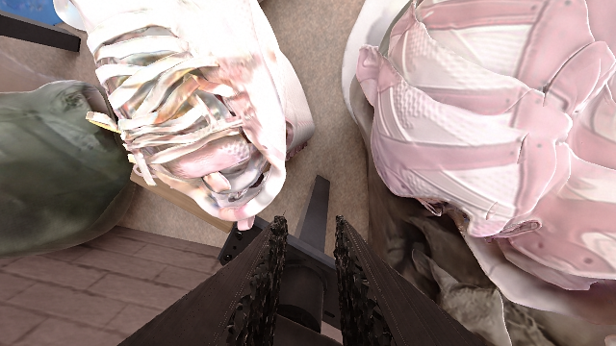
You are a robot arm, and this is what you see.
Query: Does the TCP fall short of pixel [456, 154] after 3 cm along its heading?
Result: yes
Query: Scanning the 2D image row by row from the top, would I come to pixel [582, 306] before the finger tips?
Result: no
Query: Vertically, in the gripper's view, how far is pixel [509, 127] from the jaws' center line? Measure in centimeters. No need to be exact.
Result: 3 cm up
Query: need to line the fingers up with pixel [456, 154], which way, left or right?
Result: right
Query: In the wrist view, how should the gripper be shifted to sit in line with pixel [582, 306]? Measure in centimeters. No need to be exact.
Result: 23 cm to the right, 12 cm down
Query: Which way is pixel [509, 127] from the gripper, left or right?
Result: right
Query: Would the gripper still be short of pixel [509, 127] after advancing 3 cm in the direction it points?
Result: yes
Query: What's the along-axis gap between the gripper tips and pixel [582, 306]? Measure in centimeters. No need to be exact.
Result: 3 cm
